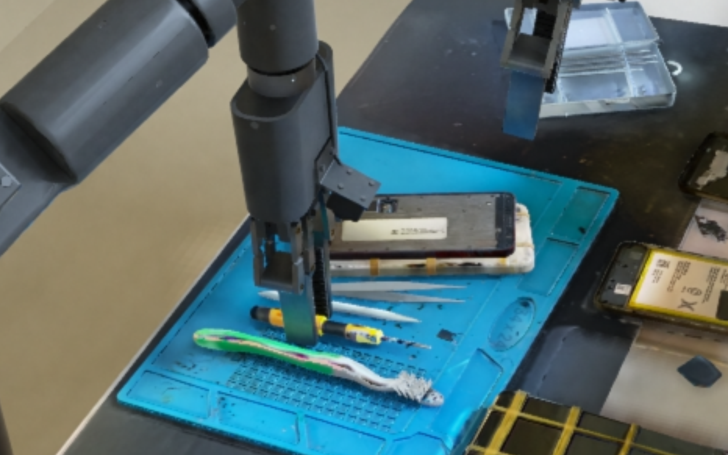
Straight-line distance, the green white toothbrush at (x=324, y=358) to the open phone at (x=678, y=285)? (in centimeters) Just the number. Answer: 25
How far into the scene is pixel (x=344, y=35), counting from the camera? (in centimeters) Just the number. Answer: 297
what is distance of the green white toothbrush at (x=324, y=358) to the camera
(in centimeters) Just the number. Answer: 120
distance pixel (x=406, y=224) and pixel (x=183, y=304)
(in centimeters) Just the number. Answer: 17
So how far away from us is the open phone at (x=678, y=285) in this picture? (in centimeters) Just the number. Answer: 126
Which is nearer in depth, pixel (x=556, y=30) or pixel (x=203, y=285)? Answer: pixel (x=556, y=30)
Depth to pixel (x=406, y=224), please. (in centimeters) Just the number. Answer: 131
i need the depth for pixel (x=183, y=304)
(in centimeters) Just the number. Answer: 128
